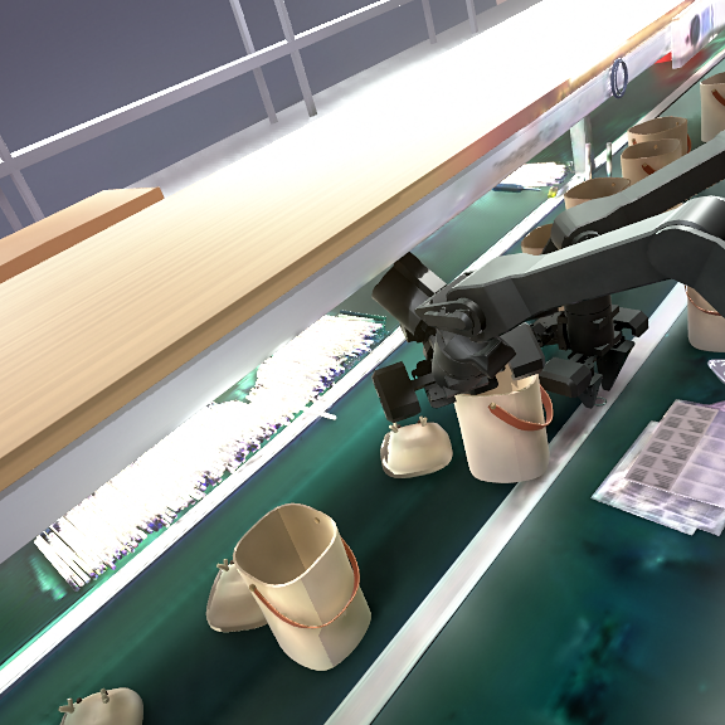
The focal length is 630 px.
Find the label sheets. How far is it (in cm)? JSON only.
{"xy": [710, 465], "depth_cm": 74.3}
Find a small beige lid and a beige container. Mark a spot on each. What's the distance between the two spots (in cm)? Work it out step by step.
Small beige lid: at (398, 461), depth ≈ 90.2 cm
Beige container: at (283, 549), depth ≈ 73.6 cm
Difference in the image plane ≈ 17.8 cm
Depth difference = 90.2 − 73.6 = 16.6 cm
Total distance = √(difference in the image plane² + depth difference²) = √(17.8² + 16.6²) = 24.3 cm
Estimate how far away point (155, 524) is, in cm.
98.8
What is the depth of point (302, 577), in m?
0.62
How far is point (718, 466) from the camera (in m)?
0.74
